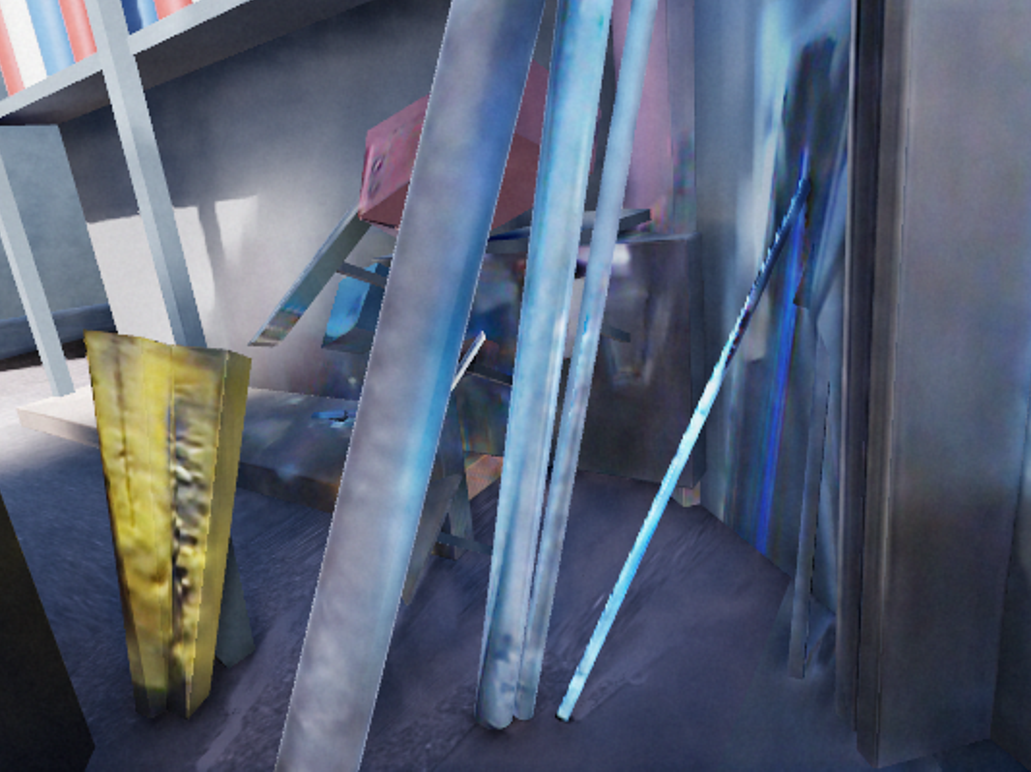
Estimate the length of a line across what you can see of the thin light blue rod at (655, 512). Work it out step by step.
Real size: about 42.5 cm
Edge pixels: (560, 721), (807, 180)
Size in the image = sqrt((807 - 560)^2 + (721 - 180)^2) = 595 px
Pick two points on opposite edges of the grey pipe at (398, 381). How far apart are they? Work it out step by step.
Real size: about 4.8 cm
Edge pixels: (365, 374), (450, 394)
Size in the image = sqrt((450 - 365)^2 + (394 - 374)^2) = 87 px
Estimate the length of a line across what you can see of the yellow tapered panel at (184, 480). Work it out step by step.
Real size: about 27.7 cm
Edge pixels: (166, 344), (212, 675)
Size in the image = sqrt((212 - 166)^2 + (675 - 344)^2) = 334 px
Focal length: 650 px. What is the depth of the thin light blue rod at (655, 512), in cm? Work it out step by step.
Distance = focal length * real size / size in the image = 650 * 42.5 / 595 = 46.4 cm
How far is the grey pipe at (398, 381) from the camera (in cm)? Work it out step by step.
Distance = focal length * real size / size in the image = 650 * 4.8 / 87 = 35.9 cm
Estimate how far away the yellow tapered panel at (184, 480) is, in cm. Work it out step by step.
Distance = focal length * real size / size in the image = 650 * 27.7 / 334 = 53.9 cm
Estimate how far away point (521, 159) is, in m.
0.47
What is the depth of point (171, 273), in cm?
103.5
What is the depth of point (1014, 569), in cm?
37.6
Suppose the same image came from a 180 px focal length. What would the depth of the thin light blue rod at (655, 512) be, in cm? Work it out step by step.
Distance = focal length * real size / size in the image = 180 * 42.5 / 595 = 12.9 cm
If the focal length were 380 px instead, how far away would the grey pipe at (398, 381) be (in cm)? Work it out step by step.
Distance = focal length * real size / size in the image = 380 * 4.8 / 87 = 21.0 cm
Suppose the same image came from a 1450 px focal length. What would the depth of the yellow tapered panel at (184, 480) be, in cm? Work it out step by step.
Distance = focal length * real size / size in the image = 1450 * 27.7 / 334 = 120.3 cm
